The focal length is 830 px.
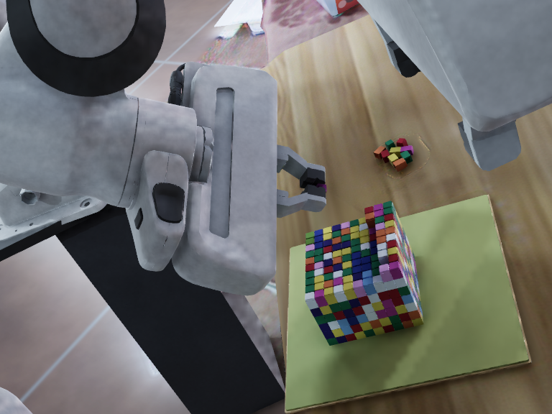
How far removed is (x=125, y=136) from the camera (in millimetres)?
608

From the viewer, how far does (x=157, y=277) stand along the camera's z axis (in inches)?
43.13

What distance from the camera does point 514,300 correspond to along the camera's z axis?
0.656 metres

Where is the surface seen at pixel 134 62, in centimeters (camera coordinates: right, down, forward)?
(-9.1, -9.3, 53.2)

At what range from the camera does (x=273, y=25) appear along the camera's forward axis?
122.0 centimetres

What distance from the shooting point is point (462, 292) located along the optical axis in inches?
26.76

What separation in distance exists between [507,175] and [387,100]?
0.208 meters

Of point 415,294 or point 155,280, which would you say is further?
point 155,280

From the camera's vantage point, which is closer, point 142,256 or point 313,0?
point 142,256

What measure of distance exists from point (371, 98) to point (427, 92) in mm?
66

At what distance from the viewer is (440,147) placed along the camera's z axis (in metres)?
0.836

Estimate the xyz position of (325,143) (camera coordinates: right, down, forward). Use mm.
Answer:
(55, -70, 920)

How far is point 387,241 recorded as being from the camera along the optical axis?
658 mm

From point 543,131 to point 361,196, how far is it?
0.595ft

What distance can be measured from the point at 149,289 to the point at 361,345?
486mm

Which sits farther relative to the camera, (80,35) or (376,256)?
(376,256)

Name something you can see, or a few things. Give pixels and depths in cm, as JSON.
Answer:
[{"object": "yellow-green board", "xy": [446, 264], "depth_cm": 71.0}, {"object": "multicoloured brick cube", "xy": [347, 263], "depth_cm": 67.1}]

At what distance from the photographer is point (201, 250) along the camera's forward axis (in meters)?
0.603
